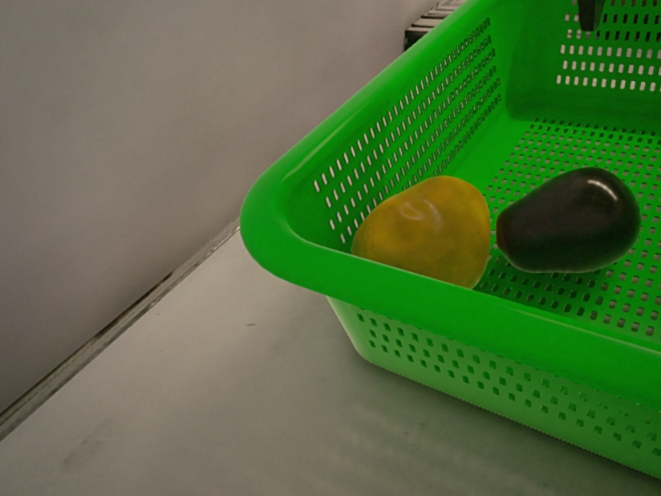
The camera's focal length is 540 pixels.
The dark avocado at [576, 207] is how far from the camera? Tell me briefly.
Close to 268 mm.
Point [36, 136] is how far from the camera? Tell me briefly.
Close to 333 mm.
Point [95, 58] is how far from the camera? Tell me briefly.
Close to 348 mm.
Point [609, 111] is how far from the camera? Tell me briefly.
Close to 427 mm.
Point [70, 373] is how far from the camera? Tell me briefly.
Close to 352 mm.
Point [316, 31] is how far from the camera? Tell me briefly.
Close to 518 mm.
